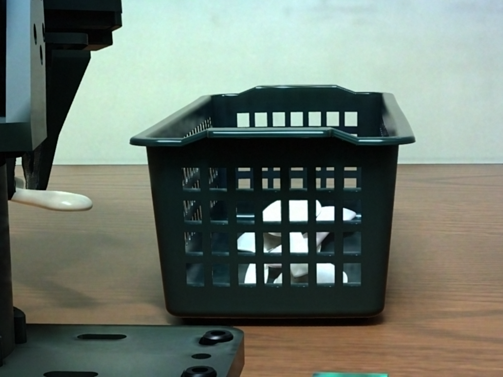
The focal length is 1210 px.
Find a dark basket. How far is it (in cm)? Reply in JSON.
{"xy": [197, 264], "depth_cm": 66.6}
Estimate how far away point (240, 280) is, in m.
0.632
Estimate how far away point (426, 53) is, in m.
1.103
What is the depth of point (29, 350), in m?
0.375
